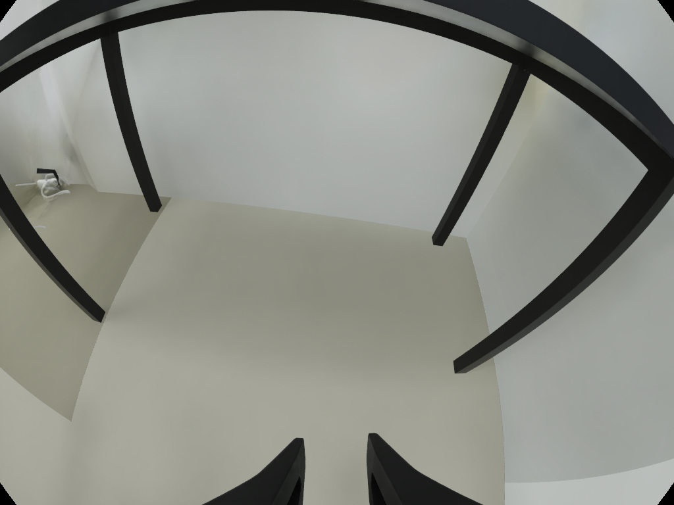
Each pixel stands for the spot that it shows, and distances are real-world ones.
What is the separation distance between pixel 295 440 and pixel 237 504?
44 mm

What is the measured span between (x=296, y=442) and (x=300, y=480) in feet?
0.046

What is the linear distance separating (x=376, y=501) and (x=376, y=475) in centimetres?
1.3

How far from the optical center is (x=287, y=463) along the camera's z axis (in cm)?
6.1

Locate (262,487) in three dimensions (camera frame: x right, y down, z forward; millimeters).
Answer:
(-17, 53, 46)

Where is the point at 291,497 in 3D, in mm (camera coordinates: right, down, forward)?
(-14, 77, 64)

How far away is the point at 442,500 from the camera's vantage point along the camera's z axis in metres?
0.036

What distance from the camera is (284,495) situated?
0.050 metres

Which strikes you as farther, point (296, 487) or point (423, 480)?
point (296, 487)

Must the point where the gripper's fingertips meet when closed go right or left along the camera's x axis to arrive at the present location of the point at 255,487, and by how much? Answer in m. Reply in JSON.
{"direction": "left", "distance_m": 0.018}

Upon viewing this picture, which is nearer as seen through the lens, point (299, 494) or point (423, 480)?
point (423, 480)

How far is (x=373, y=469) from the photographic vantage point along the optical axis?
2.57 inches

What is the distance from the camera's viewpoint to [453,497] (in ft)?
0.118

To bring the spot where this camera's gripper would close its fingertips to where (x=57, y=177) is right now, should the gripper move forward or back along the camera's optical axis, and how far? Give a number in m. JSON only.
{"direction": "forward", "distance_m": 0.770}

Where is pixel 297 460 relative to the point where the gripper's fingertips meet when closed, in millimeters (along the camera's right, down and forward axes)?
(-11, -8, -16)

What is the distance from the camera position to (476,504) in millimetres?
32

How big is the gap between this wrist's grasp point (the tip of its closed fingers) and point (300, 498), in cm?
2.3

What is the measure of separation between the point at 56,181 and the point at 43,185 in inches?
4.72

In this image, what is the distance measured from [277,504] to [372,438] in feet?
0.136

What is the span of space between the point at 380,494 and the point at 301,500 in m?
0.026

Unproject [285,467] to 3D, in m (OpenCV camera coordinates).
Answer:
(-0.013, 0.057, 0.058)

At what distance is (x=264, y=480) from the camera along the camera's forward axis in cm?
4.9

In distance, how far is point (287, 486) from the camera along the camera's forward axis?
5.3 cm

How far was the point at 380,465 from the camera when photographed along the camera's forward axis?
57 mm
